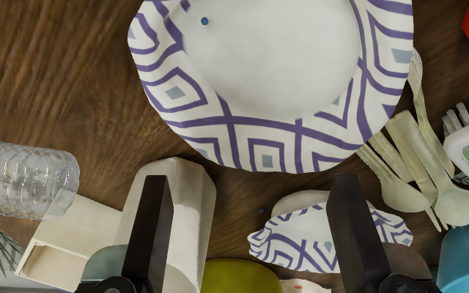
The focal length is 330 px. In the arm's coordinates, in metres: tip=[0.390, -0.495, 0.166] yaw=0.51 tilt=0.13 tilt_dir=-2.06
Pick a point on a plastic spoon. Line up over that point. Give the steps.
Plastic spoon: at (396, 190)
Going straight down, the gripper lands at: (263, 36)
Error right in the picture ≈ 0.122 m
Error up in the picture ≈ -0.134 m
Picture right, in the arm's axes = (cos(yaw), sin(yaw)) = (cos(0.51), sin(0.51)) = (0.873, 0.488)
Picture up, in the arm's axes = (-sin(yaw), cos(yaw)) = (-0.488, 0.873)
Move = error right · picture right + error up · picture up = 0.122 · (0.873, 0.488) + (-0.134) · (-0.488, 0.873) = (0.172, -0.057) m
Target = tip + move = (0.390, -0.495) + (0.172, -0.057) = (0.562, -0.552) m
Length of the move = √(0.172² + (-0.057)²) = 0.181 m
Lined up before moving (within 0.02 m)? 0.181 ≥ 0.02, so no
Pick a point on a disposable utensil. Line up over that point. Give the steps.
Disposable utensil: at (388, 154)
Going straight down, the gripper lands at: (263, 36)
Error right in the picture ≈ 0.103 m
Error up in the picture ≈ -0.094 m
Picture right, in the arm's axes = (cos(yaw), sin(yaw)) = (cos(0.51), sin(0.51)) = (0.873, 0.488)
Picture up, in the arm's axes = (-sin(yaw), cos(yaw)) = (-0.488, 0.873)
Move = error right · picture right + error up · picture up = 0.103 · (0.873, 0.488) + (-0.094) · (-0.488, 0.873) = (0.136, -0.032) m
Target = tip + move = (0.390, -0.495) + (0.136, -0.032) = (0.526, -0.527) m
Length of the move = √(0.136² + (-0.032)²) = 0.140 m
Lined up before moving (within 0.02 m)? 0.140 ≥ 0.02, so no
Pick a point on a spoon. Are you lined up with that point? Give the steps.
Spoon: at (451, 212)
Going straight down, the gripper lands at: (263, 36)
Error right in the picture ≈ 0.180 m
Error up in the picture ≈ -0.161 m
Picture right, in the arm's axes = (cos(yaw), sin(yaw)) = (cos(0.51), sin(0.51)) = (0.873, 0.488)
Picture up, in the arm's axes = (-sin(yaw), cos(yaw)) = (-0.488, 0.873)
Move = error right · picture right + error up · picture up = 0.180 · (0.873, 0.488) + (-0.161) · (-0.488, 0.873) = (0.236, -0.053) m
Target = tip + move = (0.390, -0.495) + (0.236, -0.053) = (0.626, -0.548) m
Length of the move = √(0.236² + (-0.053)²) = 0.242 m
Lined up (within 0.02 m)? 0.242 ≥ 0.02, so no
